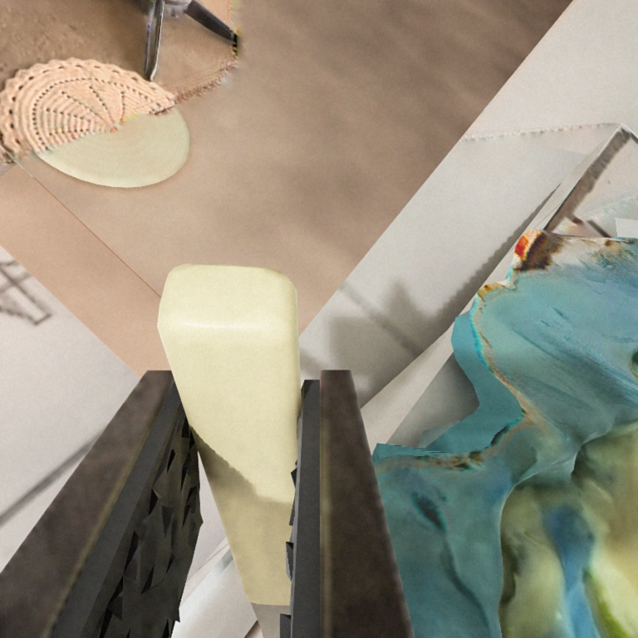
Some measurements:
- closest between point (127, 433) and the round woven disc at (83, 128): Point (127, 433).
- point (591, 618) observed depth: 263 millimetres.
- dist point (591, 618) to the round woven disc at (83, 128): 1428 millimetres.
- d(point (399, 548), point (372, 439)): 98 millimetres.
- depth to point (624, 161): 556 millimetres.
